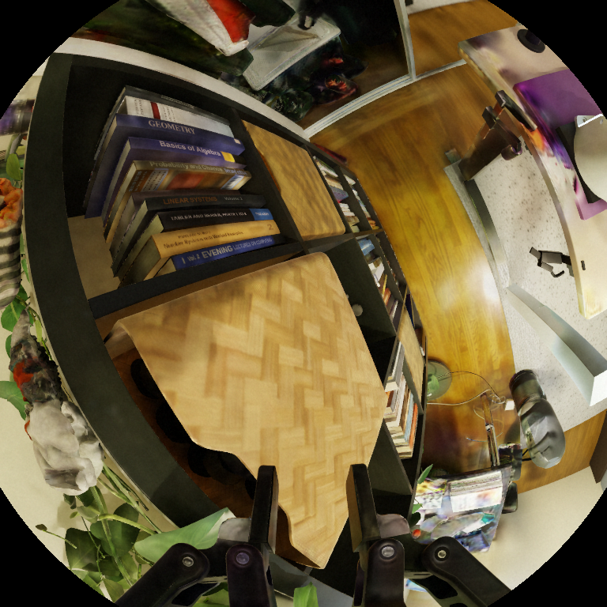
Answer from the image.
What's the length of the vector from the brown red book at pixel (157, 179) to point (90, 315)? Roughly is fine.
They're about 22 centimetres apart.

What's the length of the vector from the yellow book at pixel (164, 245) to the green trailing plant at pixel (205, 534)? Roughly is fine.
They're about 26 centimetres apart.

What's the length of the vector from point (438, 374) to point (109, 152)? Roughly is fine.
They're about 179 centimetres apart.

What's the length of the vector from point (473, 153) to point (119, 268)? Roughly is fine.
They're about 119 centimetres apart.

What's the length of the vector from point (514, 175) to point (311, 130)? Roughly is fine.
They're about 126 centimetres apart.

